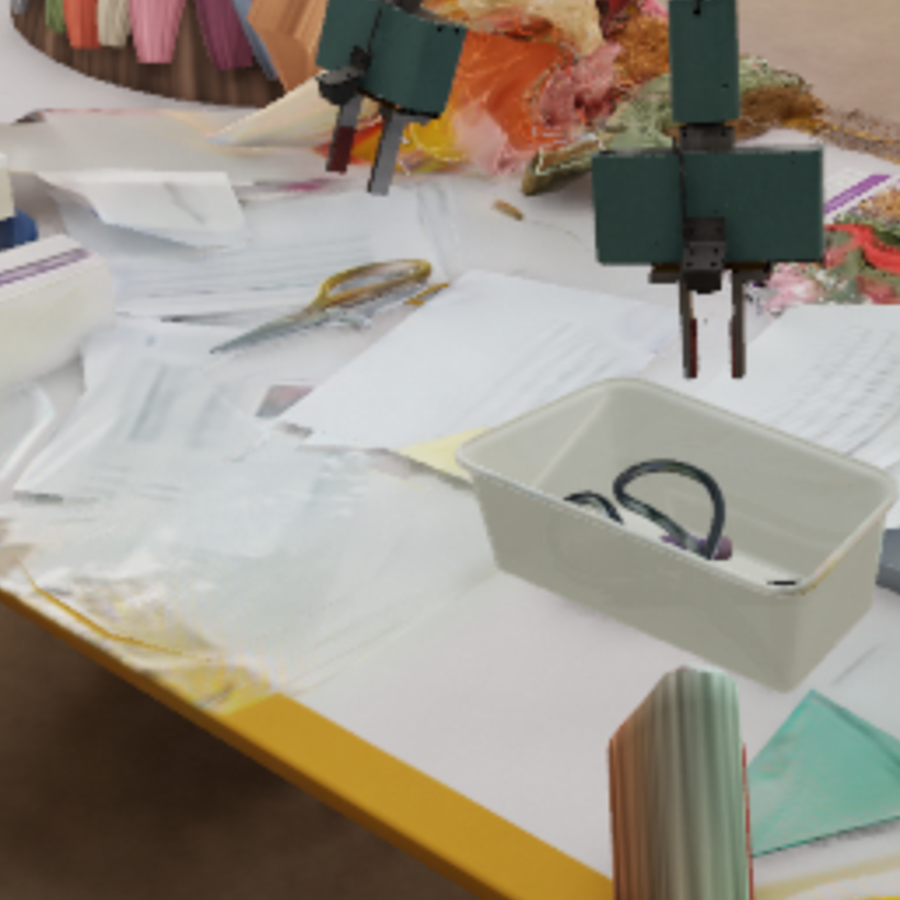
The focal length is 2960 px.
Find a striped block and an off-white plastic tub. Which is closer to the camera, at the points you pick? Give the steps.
Striped block: at (688, 817), depth ~ 170.4 cm
Off-white plastic tub: at (803, 527), depth ~ 204.4 cm
Compare the depths: 170.4 < 204.4
Answer: striped block
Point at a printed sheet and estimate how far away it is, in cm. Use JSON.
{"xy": [467, 348], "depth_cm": 239.3}
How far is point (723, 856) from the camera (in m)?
1.713
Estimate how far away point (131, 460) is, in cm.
225.7
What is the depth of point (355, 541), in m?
2.141
